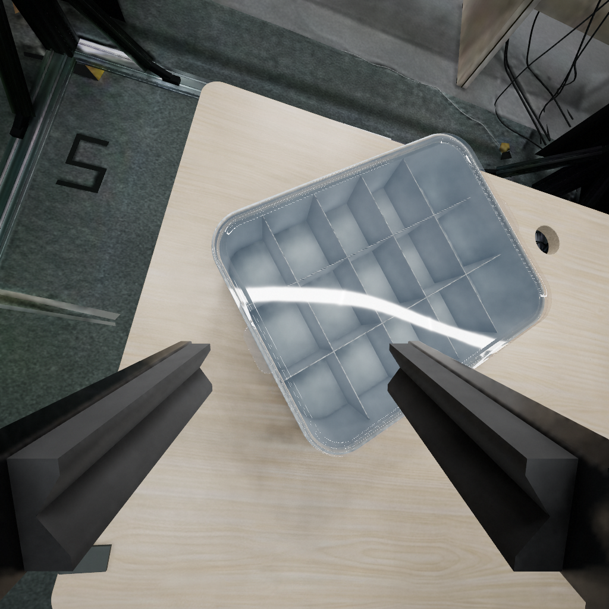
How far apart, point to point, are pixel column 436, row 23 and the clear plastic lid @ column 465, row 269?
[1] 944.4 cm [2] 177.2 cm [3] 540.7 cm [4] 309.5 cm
2
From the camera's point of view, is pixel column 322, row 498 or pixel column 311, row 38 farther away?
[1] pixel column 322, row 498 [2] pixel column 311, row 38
2
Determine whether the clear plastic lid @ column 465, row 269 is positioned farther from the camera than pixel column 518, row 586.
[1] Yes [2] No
2
